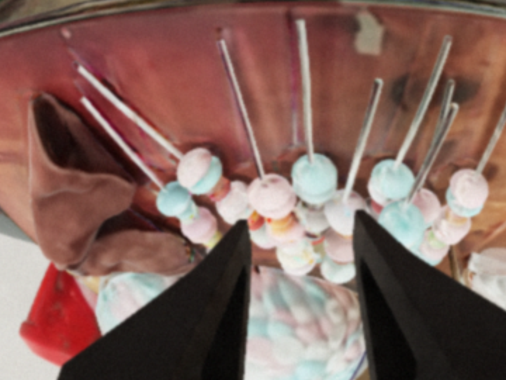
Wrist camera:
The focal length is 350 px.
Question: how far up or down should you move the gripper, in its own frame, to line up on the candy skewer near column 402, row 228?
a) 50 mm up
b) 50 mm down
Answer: b)

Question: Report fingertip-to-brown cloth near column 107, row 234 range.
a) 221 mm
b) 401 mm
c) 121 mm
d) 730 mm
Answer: a)

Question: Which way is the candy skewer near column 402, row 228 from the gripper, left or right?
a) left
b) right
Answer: b)

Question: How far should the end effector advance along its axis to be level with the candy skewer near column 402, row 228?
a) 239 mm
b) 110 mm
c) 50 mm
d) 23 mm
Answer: c)

